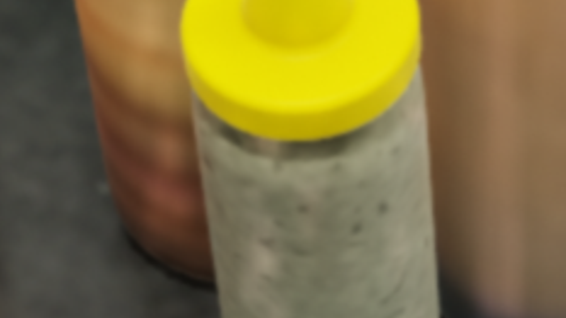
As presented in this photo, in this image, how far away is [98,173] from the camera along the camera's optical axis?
0.88 metres

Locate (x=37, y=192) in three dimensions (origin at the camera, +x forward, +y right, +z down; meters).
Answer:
(0.876, -0.059, 0.008)

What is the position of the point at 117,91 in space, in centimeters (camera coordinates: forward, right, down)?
(80.9, -3.7, -1.5)

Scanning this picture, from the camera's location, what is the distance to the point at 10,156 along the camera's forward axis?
2.899 feet

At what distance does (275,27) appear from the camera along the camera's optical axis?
2.313ft

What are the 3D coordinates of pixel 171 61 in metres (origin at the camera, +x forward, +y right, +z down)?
(0.788, -0.024, -0.021)

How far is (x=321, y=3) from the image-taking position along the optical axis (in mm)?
702

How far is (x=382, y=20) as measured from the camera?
0.71 m

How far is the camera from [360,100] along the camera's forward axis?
2.312 feet

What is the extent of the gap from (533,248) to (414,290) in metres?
0.04

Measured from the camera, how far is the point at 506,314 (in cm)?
80.9

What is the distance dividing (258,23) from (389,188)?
0.05 m

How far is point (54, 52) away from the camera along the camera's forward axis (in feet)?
2.96

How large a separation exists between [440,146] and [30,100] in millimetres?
149

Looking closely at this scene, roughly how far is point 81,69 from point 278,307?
0.531ft

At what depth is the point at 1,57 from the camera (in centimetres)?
90.4

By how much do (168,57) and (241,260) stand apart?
2.33 inches
